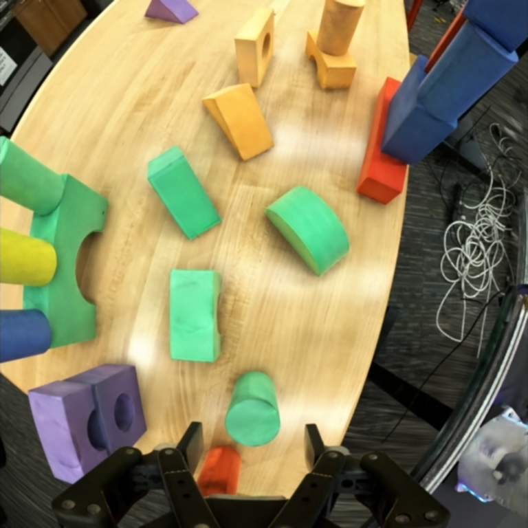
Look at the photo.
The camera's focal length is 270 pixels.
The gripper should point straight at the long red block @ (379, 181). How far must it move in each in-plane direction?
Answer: 109 mm to the right and 190 mm up
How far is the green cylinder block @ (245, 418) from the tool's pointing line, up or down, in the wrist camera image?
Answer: 6 mm up
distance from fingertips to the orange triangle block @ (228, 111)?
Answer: 266 mm
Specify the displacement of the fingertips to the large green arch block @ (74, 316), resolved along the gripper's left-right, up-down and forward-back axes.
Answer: 170 mm to the left, 66 mm up and 47 mm forward
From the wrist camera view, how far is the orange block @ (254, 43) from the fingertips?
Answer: 328 mm
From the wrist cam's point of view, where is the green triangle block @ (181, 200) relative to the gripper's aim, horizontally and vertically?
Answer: 67 mm to the left and 173 mm up
